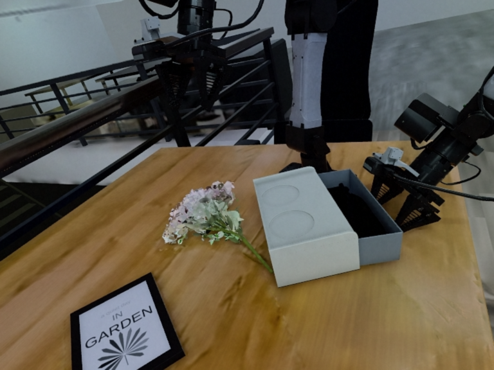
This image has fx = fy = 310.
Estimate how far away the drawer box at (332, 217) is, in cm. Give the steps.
Physical span ≈ 22.2 cm
Edges: (265, 233), (382, 206)
Span in pixels = √((382 − 265)² + (233 − 206)²) = 120 px
Depth = focal length × physical span ÷ span in pixels = 310 × 22.2 ÷ 120 = 57.4 cm
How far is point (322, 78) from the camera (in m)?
1.531
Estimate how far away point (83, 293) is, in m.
0.625
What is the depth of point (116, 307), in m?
0.556
